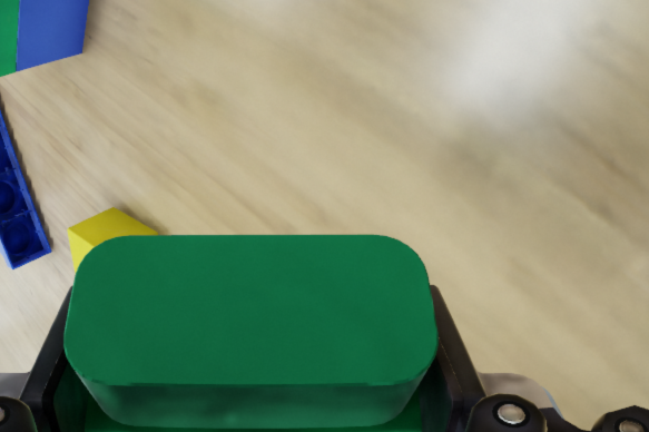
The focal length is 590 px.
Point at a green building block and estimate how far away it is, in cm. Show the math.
Pixel: (297, 315)
Edge pixels: (64, 349), (437, 347)
Apparent span = √((437 - 64)² + (349 - 347)²) = 373 px
Physical span ≈ 5.8 cm
Distance = focal length · physical span / apparent span = 590 · 5.8 / 373 = 9.2 cm
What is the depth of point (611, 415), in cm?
7.5
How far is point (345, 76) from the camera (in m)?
0.181
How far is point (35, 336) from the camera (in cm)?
51.4
